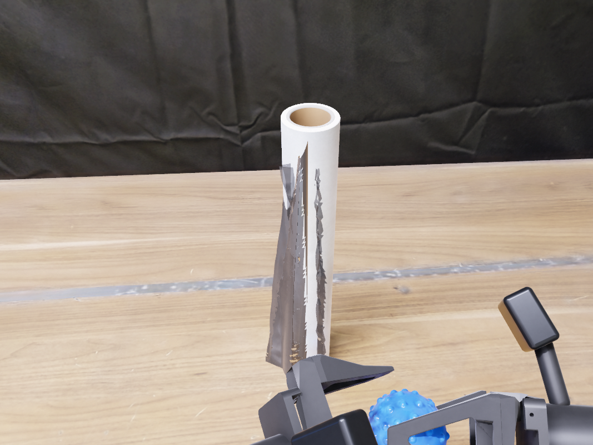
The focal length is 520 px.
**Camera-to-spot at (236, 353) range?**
Roughly 0.602 m

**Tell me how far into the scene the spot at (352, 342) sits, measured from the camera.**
Roughly 0.610 m

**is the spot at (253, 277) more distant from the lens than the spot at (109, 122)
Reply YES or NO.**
NO

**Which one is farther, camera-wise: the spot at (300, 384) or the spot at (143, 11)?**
The spot at (143, 11)

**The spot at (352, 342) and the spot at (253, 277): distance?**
Roughly 0.166 m

